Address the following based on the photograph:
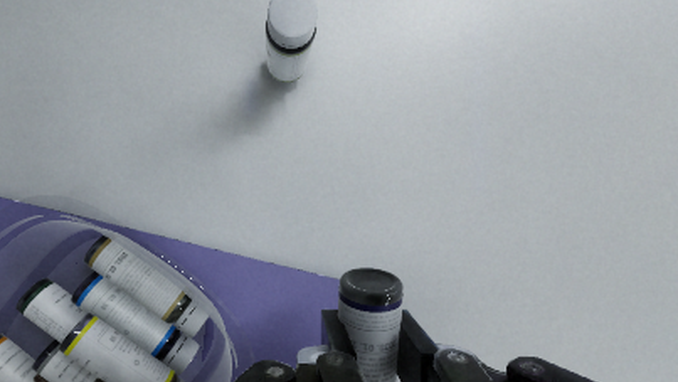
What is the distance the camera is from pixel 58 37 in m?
0.214

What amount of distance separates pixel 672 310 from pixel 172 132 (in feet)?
1.113

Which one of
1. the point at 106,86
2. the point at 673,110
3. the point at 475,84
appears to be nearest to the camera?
the point at 106,86

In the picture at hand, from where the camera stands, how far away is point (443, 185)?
26.0 cm

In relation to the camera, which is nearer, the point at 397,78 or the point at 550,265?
the point at 397,78

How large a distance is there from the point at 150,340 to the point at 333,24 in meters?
0.217

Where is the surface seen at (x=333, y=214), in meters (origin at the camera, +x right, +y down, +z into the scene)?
(-0.006, 0.015, 0.249)

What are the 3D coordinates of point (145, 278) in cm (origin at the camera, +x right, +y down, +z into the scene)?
(-11.1, 5.0, 20.4)

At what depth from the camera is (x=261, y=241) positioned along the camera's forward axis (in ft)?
0.793

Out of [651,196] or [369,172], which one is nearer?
[369,172]

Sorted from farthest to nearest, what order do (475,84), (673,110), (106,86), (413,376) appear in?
(673,110)
(475,84)
(106,86)
(413,376)

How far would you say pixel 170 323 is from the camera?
21.7cm

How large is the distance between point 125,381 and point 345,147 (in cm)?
18.3

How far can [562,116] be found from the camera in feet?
0.888

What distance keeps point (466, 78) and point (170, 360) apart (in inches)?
9.69

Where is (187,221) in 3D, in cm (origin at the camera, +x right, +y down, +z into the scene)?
(-9.7, 1.9, 23.3)

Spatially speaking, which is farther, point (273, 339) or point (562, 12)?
point (562, 12)

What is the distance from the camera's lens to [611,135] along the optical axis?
0.277 meters

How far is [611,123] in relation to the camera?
27.6cm

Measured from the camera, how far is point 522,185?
26.9 centimetres

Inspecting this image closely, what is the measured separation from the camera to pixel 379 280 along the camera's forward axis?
151 mm

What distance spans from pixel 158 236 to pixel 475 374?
19.0cm
